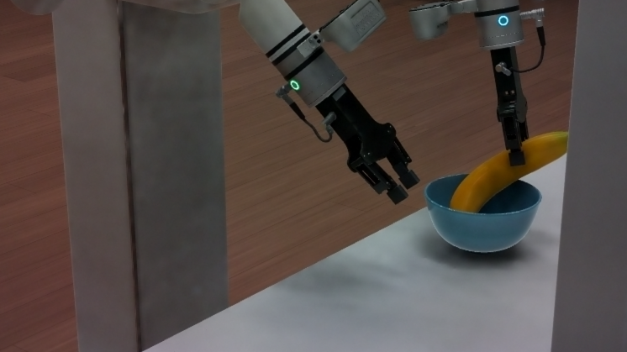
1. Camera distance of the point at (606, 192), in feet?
2
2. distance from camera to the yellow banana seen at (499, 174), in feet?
5
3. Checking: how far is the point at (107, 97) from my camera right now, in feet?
6
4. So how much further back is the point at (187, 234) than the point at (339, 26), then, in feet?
2
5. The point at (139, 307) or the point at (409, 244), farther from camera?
point at (139, 307)
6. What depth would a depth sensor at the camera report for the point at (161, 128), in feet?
6
